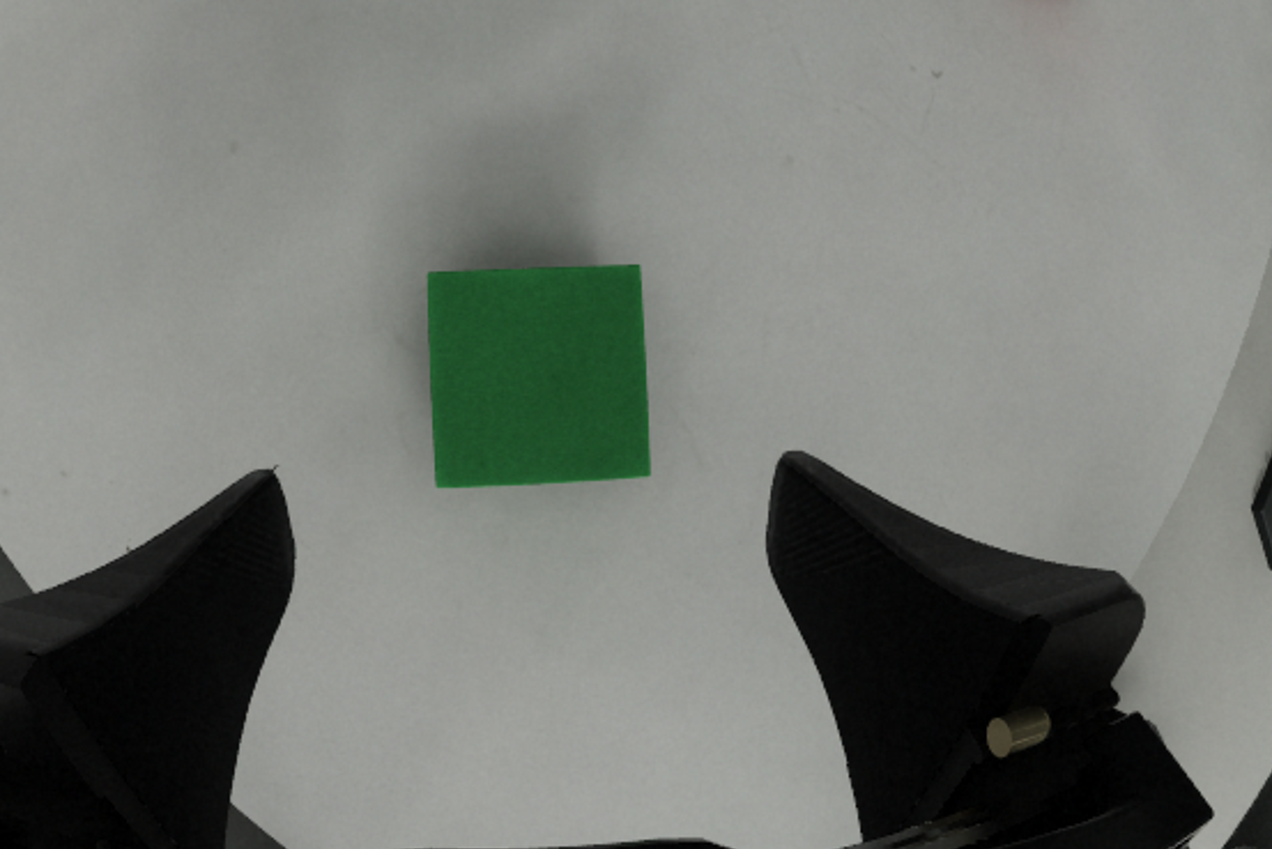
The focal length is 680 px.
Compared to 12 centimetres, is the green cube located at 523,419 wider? no
